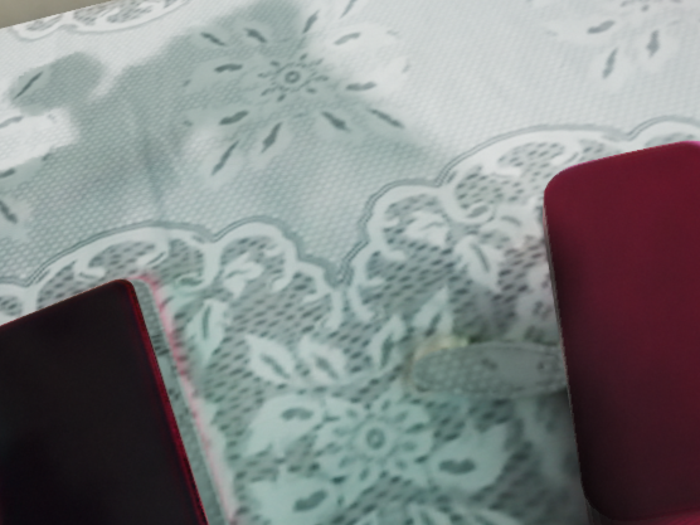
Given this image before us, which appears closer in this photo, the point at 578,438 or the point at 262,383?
the point at 578,438

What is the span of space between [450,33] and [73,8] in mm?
295

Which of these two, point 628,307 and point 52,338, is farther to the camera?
point 52,338

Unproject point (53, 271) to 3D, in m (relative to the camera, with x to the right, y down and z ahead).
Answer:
(-0.151, 0.004, 0.434)

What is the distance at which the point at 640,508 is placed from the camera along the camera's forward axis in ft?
0.88

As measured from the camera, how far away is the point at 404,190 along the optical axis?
430 millimetres

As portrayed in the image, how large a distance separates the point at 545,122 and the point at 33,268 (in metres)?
0.28

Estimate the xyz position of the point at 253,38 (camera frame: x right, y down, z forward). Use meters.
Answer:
(-0.062, -0.144, 0.548)

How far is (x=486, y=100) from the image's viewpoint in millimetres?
467

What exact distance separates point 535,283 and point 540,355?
0.04 metres

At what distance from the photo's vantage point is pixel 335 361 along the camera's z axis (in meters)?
0.37

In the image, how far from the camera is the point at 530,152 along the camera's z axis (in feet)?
1.42

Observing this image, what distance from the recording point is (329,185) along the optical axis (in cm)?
44.2

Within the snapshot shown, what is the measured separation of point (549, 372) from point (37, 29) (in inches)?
17.64

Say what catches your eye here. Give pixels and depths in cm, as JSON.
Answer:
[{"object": "black phone", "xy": [56, 373], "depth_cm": 37.4}]

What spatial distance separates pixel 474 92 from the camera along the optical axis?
1.553 ft

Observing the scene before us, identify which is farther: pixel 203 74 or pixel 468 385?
pixel 203 74

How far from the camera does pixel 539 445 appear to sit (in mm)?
326
